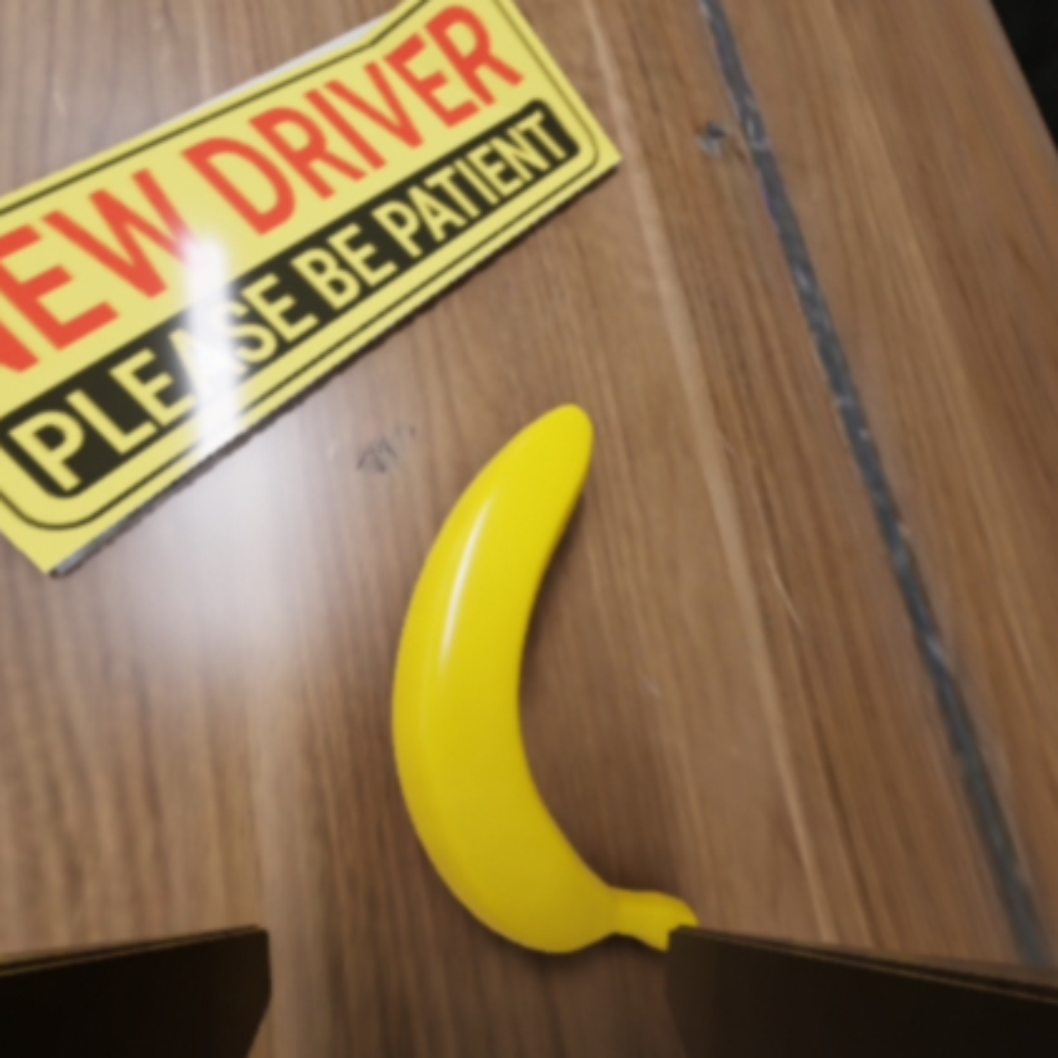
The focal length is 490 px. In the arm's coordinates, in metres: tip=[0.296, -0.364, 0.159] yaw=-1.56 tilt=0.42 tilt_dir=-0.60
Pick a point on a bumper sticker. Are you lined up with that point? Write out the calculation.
Bumper sticker: pixel (3, 385)
Where the gripper would land: (416, 825)
Offset right in the picture: about -0.118 m
Offset up in the picture: about 0.117 m
Picture right, in the arm's axes = (cos(yaw), sin(yaw)) = (cos(-1.56), sin(-1.56)) = (0.011, -1.000)
Picture up, in the arm's axes = (-sin(yaw), cos(yaw)) = (1.000, 0.011)
Move = offset right * picture right + offset up * picture up = -0.118 * (0.011, -1.000) + 0.117 * (1.000, 0.011) = (0.116, 0.119) m
Target = tip + move = (0.296, -0.364) + (0.116, 0.119) = (0.412, -0.245) m
Length of the move = sqrt(0.116^2 + 0.119^2) = 0.166 m
Lined up (within 0.02 m)? 0.166 >= 0.02, so no
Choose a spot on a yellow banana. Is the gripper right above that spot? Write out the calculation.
Yellow banana: pixel (488, 581)
Where the gripper would land: (416, 825)
Offset right in the picture: about 0.015 m
Offset up in the picture: about 0.063 m
Picture right, in the arm's axes = (cos(yaw), sin(yaw)) = (cos(-1.56), sin(-1.56)) = (0.011, -1.000)
Picture up, in the arm's axes = (-sin(yaw), cos(yaw)) = (1.000, 0.011)
Move = offset right * picture right + offset up * picture up = 0.015 * (0.011, -1.000) + 0.063 * (1.000, 0.011) = (0.063, -0.014) m
Target = tip + move = (0.296, -0.364) + (0.063, -0.014) = (0.359, -0.378) m
Length of the move = sqrt(0.063^2 + (-0.014)^2) = 0.065 m
Lined up (within 0.02 m)? 0.065 >= 0.02, so no
